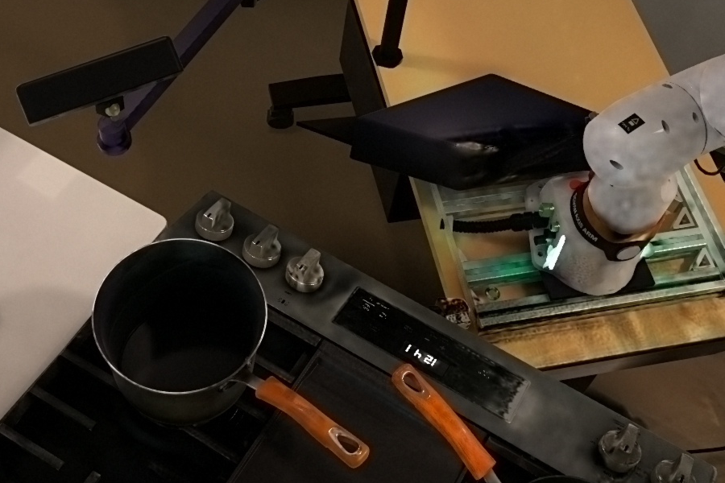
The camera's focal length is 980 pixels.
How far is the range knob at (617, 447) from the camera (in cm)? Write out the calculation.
Physical size ≈ 5.2 cm
Endpoints: (596, 449), (639, 446)
Size in the image = sqrt((639 - 596)^2 + (449 - 446)^2) = 43 px
Depth = focal length * physical size / size in the image = 980 * 5.2 / 43 = 118.5 cm
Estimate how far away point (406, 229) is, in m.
2.454
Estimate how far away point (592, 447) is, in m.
1.203
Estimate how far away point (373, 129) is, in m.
1.522
